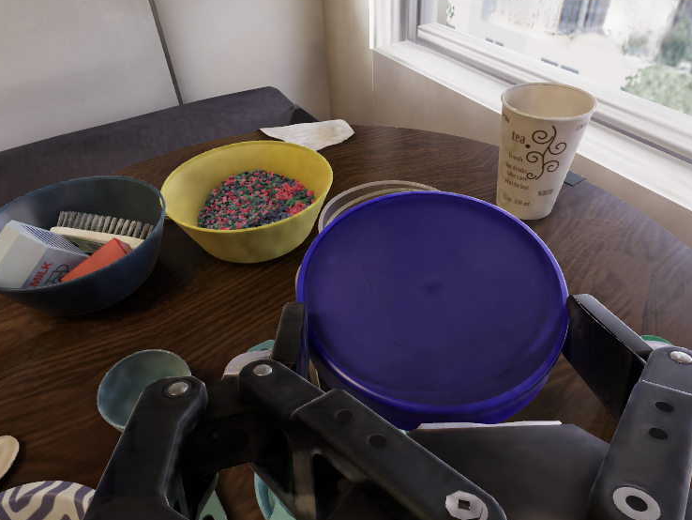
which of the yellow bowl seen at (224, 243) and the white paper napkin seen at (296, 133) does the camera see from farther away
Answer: The white paper napkin.
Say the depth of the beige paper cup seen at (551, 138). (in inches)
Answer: About 18.0 inches.
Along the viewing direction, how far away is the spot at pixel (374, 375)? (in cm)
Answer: About 14.7 centimeters.
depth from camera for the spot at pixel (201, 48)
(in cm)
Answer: About 170.1 centimeters.
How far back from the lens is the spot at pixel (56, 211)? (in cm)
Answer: About 51.1 centimeters.
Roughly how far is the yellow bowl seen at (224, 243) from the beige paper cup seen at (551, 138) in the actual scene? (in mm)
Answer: About 323 millimeters.
